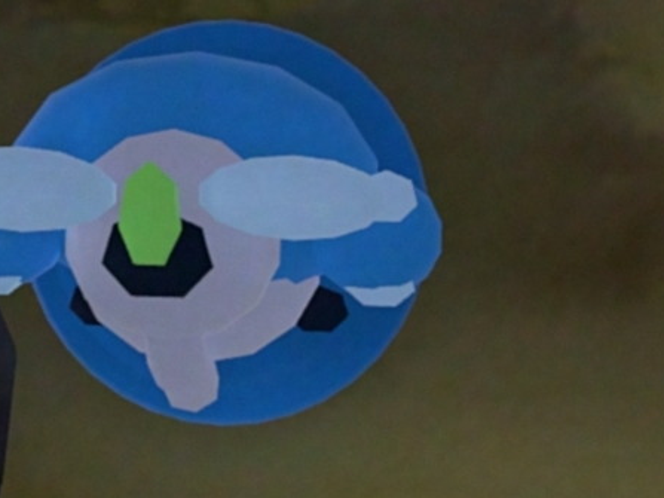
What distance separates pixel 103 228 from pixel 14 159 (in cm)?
1.0

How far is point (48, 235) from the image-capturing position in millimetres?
151

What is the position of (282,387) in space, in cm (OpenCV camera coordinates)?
(-0.5, 1.6, 17.3)

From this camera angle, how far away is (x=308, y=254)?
152mm

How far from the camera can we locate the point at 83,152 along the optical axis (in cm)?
14.8

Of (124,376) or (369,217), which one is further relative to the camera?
(124,376)

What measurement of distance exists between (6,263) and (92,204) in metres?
0.020

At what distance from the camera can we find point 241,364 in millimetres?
172

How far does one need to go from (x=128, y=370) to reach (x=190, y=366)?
0.096ft

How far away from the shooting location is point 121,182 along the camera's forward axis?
0.454ft

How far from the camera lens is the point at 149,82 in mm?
150

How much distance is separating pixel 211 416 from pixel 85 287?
36 mm

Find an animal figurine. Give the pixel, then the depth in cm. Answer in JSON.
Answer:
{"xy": [196, 220], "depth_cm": 13.6}

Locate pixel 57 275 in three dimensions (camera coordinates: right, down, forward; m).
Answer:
(-0.030, 0.003, 0.175)

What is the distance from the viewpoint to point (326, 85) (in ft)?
0.570

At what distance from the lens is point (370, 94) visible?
174 mm

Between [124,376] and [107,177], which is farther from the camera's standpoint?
[124,376]
